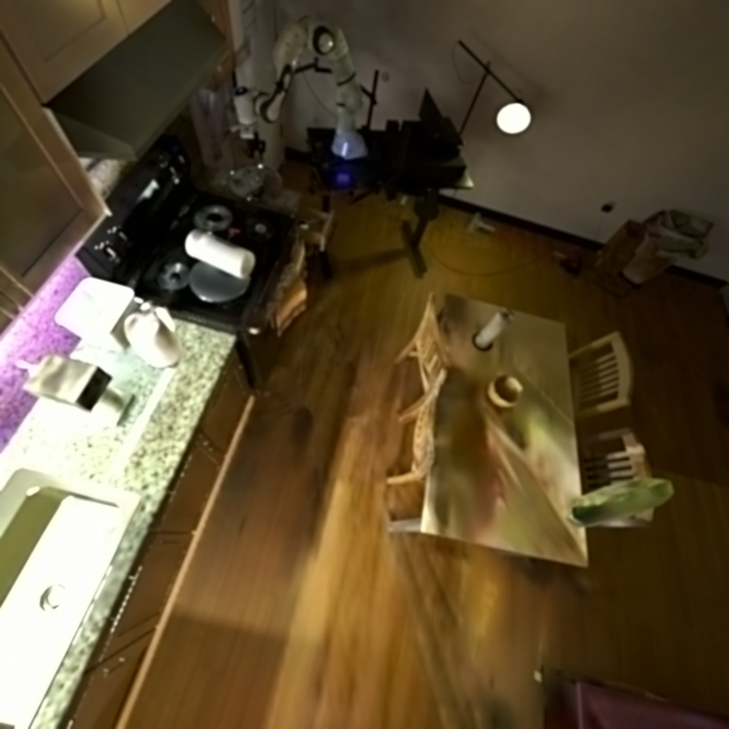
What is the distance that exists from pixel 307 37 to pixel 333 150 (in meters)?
0.614

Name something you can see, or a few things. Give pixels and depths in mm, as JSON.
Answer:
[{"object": "pot lid", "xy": [239, 182], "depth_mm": 2038}, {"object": "white kettle", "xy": [160, 342], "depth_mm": 1379}]

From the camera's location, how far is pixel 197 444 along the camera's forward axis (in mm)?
1564

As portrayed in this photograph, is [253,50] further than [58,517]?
Yes

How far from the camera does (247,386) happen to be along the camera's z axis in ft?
6.982

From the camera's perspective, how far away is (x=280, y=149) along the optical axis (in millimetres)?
3323

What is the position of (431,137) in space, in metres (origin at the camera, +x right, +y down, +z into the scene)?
(0.428, -1.443, 2.224)

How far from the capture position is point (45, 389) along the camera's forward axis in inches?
43.95

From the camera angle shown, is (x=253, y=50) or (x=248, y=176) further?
(x=253, y=50)

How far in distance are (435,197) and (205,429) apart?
2326 millimetres

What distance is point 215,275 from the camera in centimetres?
161.1

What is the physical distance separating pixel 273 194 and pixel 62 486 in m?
1.735

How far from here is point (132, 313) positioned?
146.5cm

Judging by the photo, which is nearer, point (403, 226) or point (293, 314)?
point (293, 314)

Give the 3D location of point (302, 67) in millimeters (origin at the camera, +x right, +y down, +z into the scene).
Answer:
(-392, -1866, 2200)

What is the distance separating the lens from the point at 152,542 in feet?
4.523

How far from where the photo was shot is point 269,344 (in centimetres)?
202.5

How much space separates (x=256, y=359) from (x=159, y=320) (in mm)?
556
